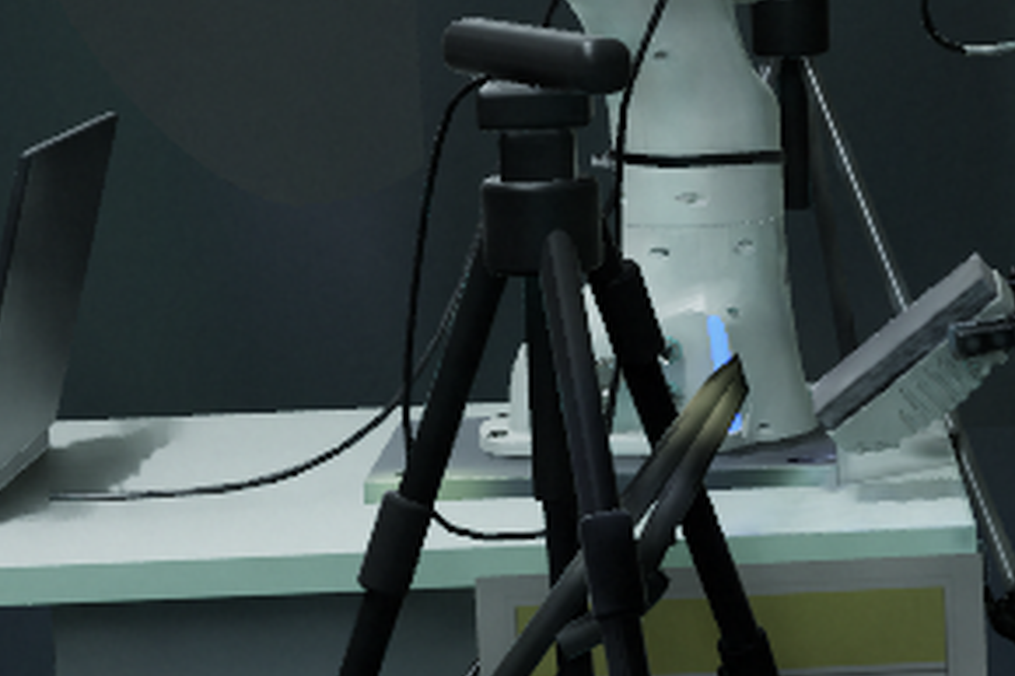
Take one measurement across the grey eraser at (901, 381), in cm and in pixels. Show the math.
True size ≈ 14.1 cm
Edges: (833, 438), (1011, 291)
Apparent size = √((1011 − 833)² + (438 − 291)²) = 231 px
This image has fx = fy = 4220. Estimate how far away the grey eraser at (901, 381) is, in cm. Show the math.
Distance from the camera = focal length × true size / apparent size = 4220 × 14.1 / 231 = 257.6 cm
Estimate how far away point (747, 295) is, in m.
2.729
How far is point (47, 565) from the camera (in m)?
2.504
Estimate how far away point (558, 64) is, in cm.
219.1
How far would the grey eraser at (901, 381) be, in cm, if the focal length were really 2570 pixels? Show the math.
Distance from the camera = focal length × true size / apparent size = 2570 × 14.1 / 231 = 156.9 cm
